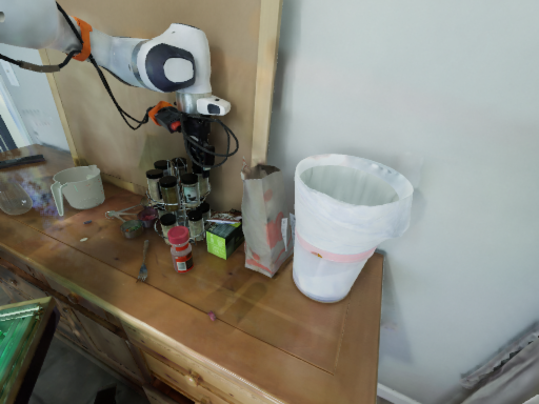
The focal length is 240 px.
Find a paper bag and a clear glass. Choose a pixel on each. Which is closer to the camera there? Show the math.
Paper bag: pixel (263, 251), depth ≈ 64.6 cm
Clear glass: pixel (14, 201), depth ≈ 79.5 cm
Compare the depths: 64.6 < 79.5
Answer: paper bag
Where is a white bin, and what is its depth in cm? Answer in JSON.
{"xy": [326, 256], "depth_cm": 52.5}
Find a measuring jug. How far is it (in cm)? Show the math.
Pixel: (84, 188)
Edge pixels: (72, 168), (82, 209)
Span in pixels = √((82 − 72)² + (209 − 168)²) = 42 px
True span ≈ 16.0 cm
Distance from the camera = focal length × true span / span in pixels = 240 × 16.0 / 42 = 91.4 cm
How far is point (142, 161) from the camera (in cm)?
89.6
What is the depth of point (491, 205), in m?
0.630
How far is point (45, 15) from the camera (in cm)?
32.5
